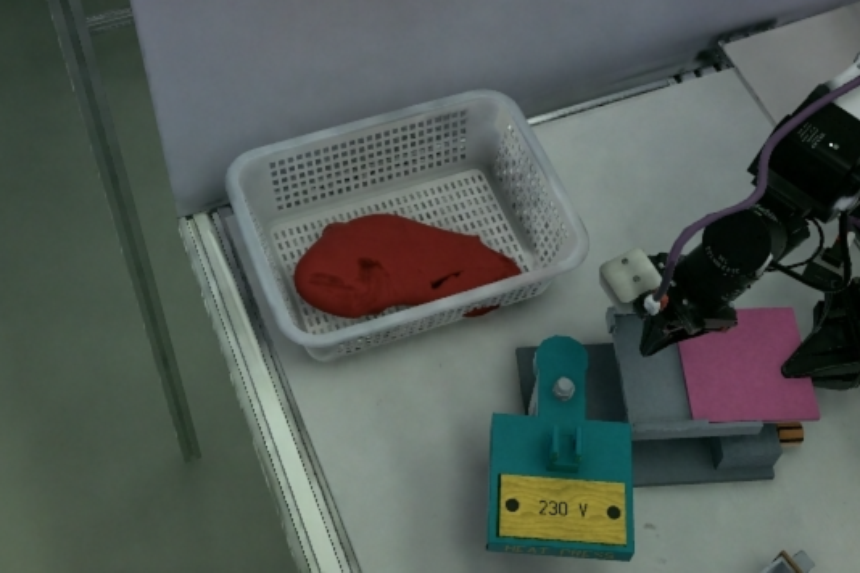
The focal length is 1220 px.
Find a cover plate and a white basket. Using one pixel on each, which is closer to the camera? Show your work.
Cover plate: at (522, 517), depth ≈ 112.2 cm
White basket: at (480, 139), depth ≈ 147.5 cm
Depths: 112.2 < 147.5
Closer: cover plate
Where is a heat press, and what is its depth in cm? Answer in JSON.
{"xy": [635, 401], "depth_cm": 123.3}
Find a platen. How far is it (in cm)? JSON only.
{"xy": [730, 361], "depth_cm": 125.5}
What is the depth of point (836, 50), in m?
1.643
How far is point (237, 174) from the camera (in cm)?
135.1
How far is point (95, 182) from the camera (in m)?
2.389
